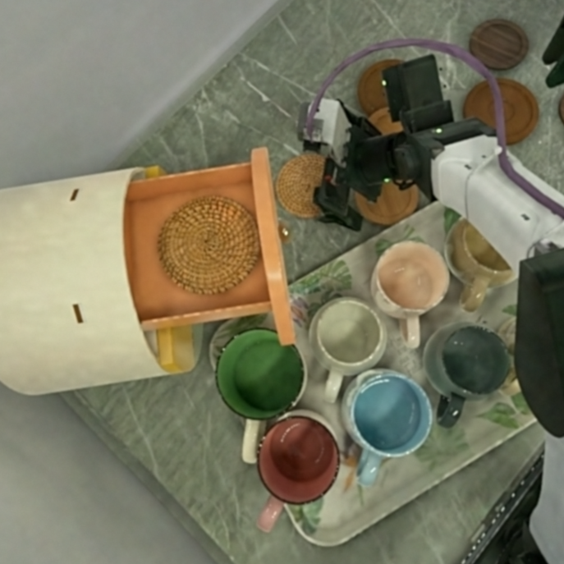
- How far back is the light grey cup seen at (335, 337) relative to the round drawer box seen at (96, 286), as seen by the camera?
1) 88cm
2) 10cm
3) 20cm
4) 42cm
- 3
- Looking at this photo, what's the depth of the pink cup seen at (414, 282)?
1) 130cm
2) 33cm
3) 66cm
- 3
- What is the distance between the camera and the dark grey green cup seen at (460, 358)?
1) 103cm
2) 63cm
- 2
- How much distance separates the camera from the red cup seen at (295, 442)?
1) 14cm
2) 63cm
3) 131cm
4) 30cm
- 2
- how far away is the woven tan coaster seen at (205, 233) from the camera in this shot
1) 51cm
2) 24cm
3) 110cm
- 1
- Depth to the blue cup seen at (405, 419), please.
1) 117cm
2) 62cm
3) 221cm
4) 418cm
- 2
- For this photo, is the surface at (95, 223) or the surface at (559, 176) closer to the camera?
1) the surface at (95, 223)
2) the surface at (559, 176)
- 1
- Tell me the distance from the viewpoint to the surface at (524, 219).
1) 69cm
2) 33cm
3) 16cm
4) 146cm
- 2
